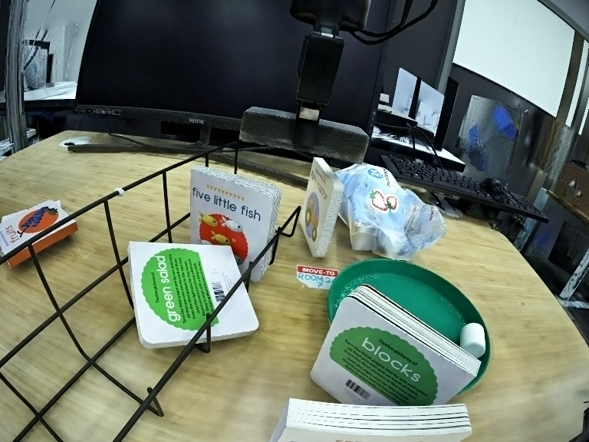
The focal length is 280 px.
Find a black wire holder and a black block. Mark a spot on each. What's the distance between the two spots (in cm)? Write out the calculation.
Black wire holder: pixel (206, 325), depth ≈ 17.2 cm
Black block: pixel (268, 123), depth ≈ 25.7 cm
Gap in the image plane ≈ 16.3 cm
Depth gap = 25.7 - 17.2 = 8.5 cm
Distance = √(gap in the image plane² + depth gap²) = √(16.3² + 8.5²) = 18.4 cm
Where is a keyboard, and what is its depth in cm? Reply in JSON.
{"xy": [445, 184], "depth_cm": 52.2}
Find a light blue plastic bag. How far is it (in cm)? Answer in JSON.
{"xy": [419, 227], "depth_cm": 37.2}
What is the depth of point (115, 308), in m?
0.220
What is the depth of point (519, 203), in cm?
55.1
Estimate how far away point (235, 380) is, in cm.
19.2
